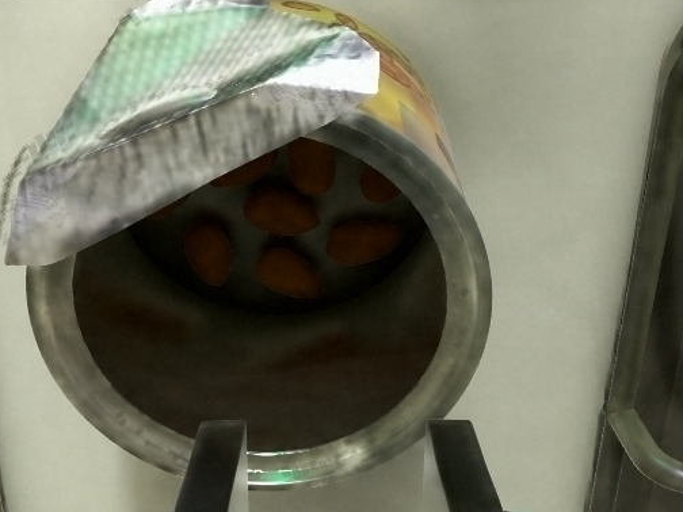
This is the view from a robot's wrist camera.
- Quick check: how far is the surface at [228, 308] from the surface at [483, 191]? A rough figure will do. Spell it out.
- Seven centimetres
- So how far away from us is the surface at [519, 416] in this picture? A rough figure will do. Spell it out.
- Twenty-nine centimetres
- What is the distance between the camera and the surface at [228, 308]? A rough figure will do. Spell it out.
- Twenty-seven centimetres
